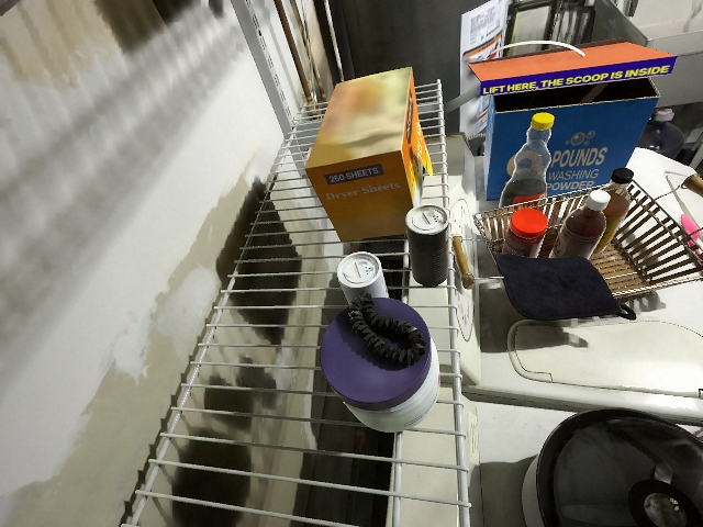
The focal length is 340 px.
Estimate the true distance between the small black can near column 428, row 260 and the dark cloth near column 561, row 288. Use millimeters.
Answer: approx 361 mm
Estimate the true distance between the spot at pixel column 49, row 481 and the orange box near column 361, row 121. Use millimeters.
Answer: approx 434 mm
Estimate the true distance between the bottle near column 533, row 188 and the wire basket near column 605, row 255. Use millimeters.
Answer: approx 199 mm
Estimate the true distance between the spot at pixel column 47, row 507 and the spot at pixel column 636, row 169. Use millimeters.
Answer: approx 1174 mm
Estimate the true distance between the spot at pixel column 9, row 298 and the spot at pixel column 432, row 382. Use millimeters.
Answer: approx 322 mm
